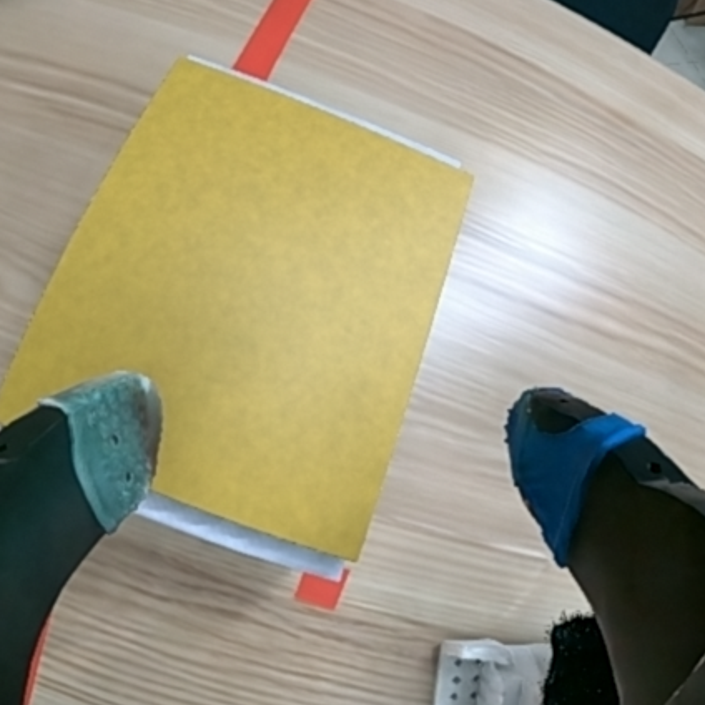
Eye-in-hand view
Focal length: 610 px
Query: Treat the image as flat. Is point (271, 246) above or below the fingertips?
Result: Above.
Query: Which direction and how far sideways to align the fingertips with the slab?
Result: Left 27 mm.
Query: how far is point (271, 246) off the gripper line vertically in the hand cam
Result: Up 2 mm.
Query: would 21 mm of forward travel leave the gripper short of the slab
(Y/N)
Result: Y.
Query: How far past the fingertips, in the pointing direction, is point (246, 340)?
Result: ~45 mm.
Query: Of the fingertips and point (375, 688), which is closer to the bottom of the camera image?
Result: Point (375, 688).
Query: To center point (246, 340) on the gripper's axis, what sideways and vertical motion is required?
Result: Left 29 mm, down 17 mm.
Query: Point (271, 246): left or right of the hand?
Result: Left.
